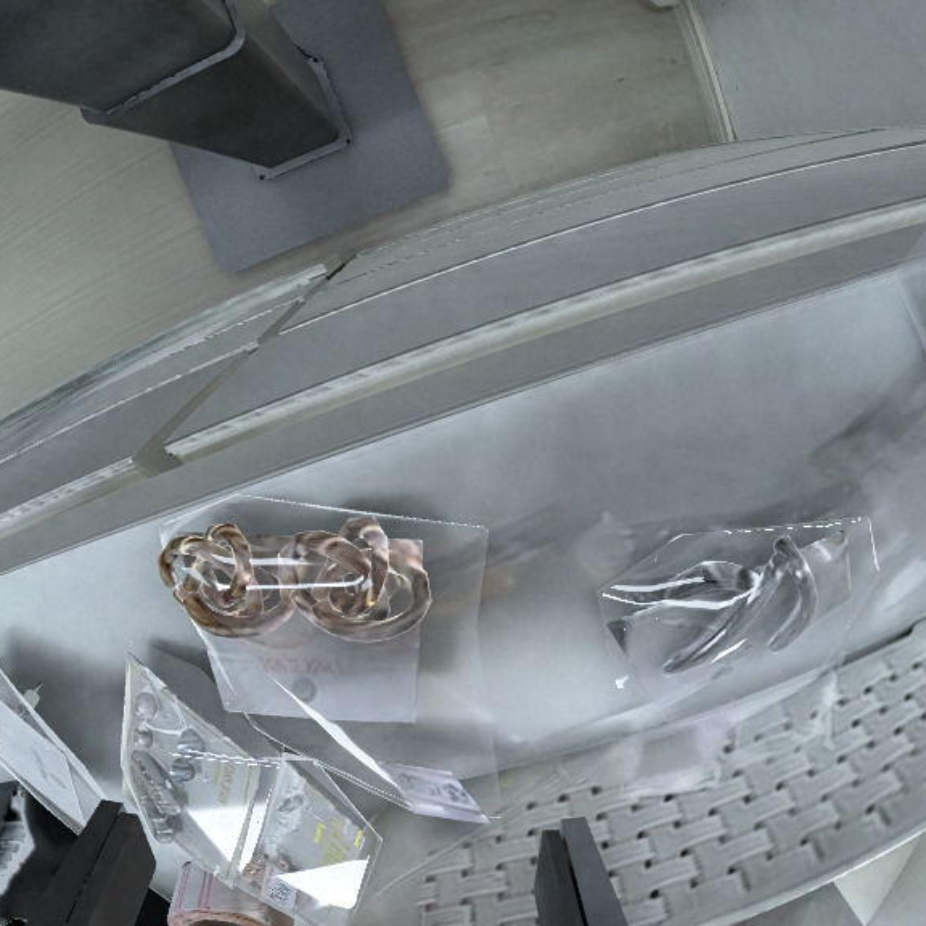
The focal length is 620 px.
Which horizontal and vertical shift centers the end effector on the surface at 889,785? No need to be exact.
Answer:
Right by 13 centimetres, then down by 2 centimetres.
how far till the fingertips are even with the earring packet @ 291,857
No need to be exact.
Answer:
3 centimetres.
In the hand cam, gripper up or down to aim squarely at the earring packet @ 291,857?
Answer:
Down.
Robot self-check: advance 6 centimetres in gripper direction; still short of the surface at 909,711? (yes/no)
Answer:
No.
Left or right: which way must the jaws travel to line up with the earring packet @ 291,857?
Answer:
Left.
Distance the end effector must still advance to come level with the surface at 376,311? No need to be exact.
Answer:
25 centimetres.
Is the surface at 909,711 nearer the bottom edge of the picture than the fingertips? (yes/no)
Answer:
No.
